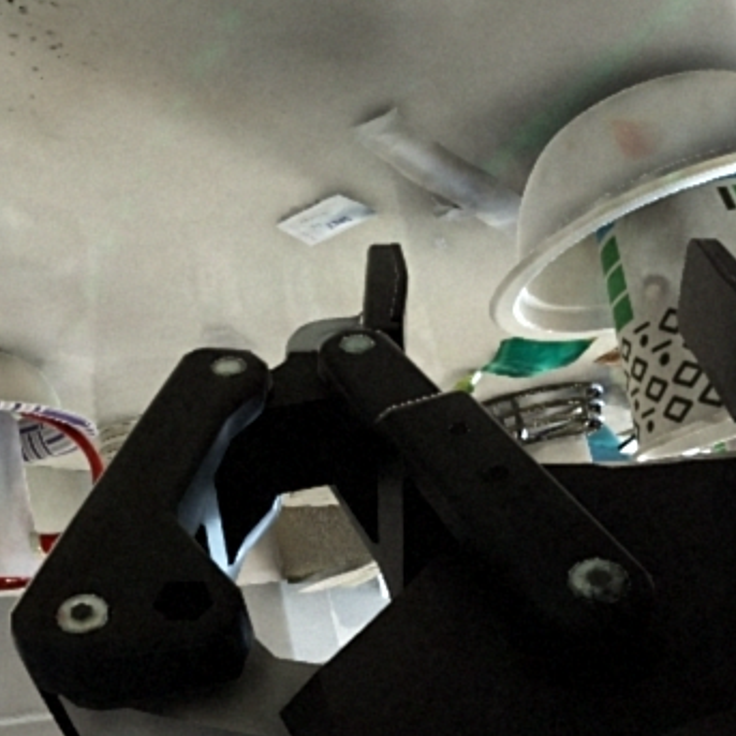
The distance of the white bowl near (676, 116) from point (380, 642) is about 21.2 centimetres.
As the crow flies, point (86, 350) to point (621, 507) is 36.4 centimetres.
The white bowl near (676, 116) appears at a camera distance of 23.5 centimetres.
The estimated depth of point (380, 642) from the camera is 7.7 centimetres.
